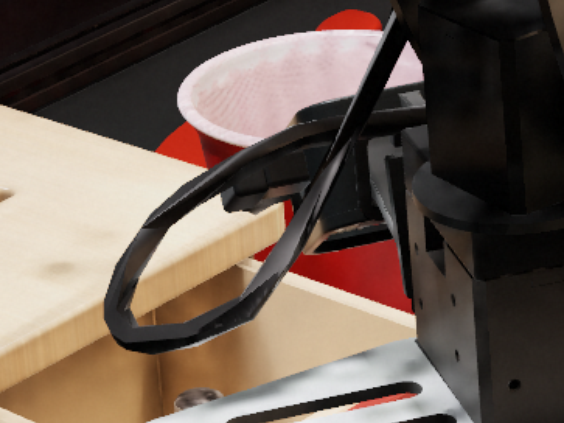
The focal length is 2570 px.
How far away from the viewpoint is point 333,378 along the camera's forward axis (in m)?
0.511

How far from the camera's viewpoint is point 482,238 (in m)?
0.466

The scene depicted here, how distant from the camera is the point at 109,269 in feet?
2.368

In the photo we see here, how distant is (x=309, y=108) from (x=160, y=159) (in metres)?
0.248

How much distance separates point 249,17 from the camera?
1.221 meters

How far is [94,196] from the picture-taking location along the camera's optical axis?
76.8cm

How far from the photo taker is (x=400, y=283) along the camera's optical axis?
32.28 inches

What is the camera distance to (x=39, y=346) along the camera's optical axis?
692 mm

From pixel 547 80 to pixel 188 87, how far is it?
0.385 meters

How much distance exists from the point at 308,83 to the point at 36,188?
0.130 metres

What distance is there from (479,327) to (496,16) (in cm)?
5.9

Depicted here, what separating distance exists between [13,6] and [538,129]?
0.709 meters

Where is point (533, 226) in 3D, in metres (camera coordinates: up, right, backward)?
(-0.003, 0.045, -0.458)

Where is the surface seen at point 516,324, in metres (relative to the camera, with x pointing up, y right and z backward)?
(-0.021, 0.043, -0.475)

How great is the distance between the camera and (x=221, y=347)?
2.520ft

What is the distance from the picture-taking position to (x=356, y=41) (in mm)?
865

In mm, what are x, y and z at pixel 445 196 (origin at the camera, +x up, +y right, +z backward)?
(3, 30, -472)

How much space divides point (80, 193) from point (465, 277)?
31.0cm
